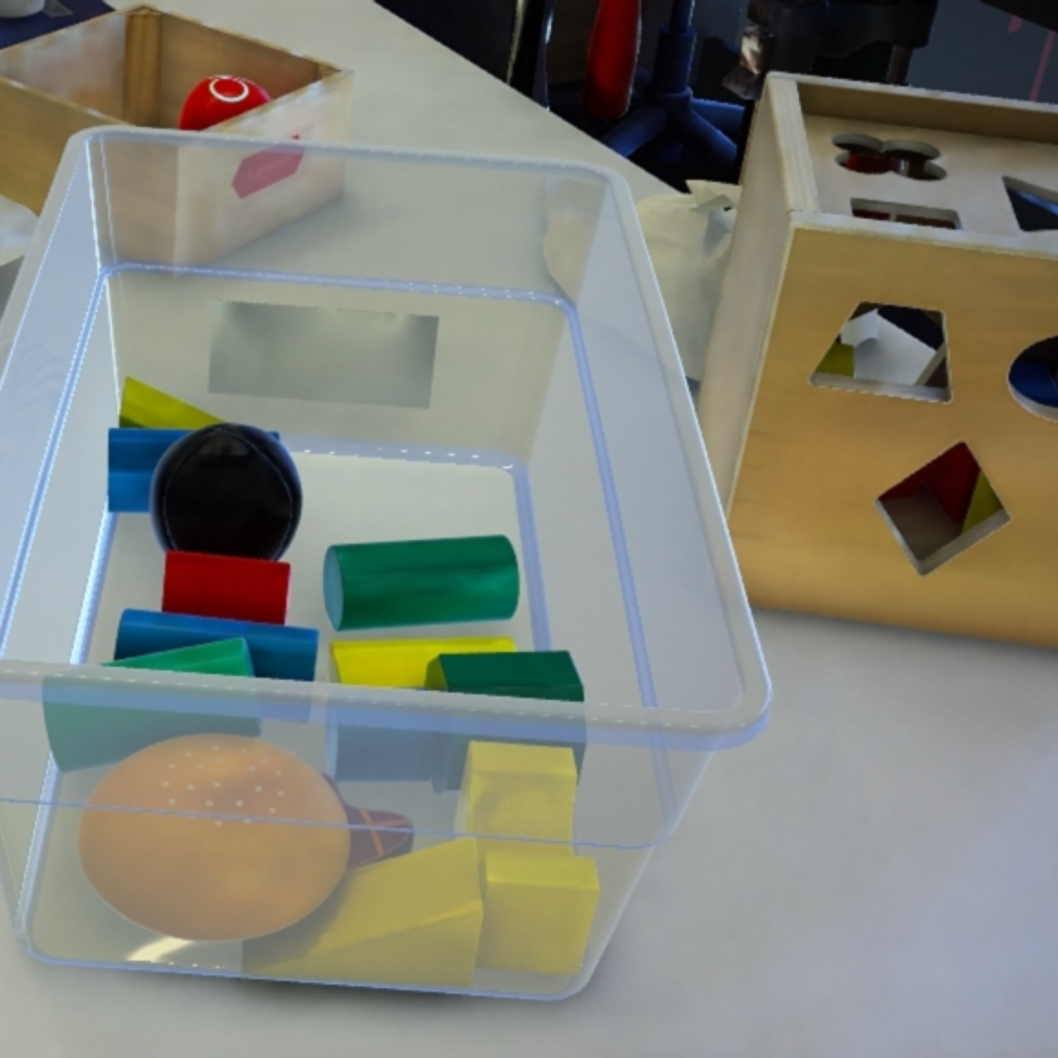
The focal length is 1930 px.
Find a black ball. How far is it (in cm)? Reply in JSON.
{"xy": [250, 482], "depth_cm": 62.0}
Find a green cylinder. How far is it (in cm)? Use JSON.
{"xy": [379, 592], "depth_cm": 61.9}
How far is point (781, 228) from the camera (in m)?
0.61
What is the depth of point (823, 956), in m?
0.53
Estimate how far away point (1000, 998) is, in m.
0.52
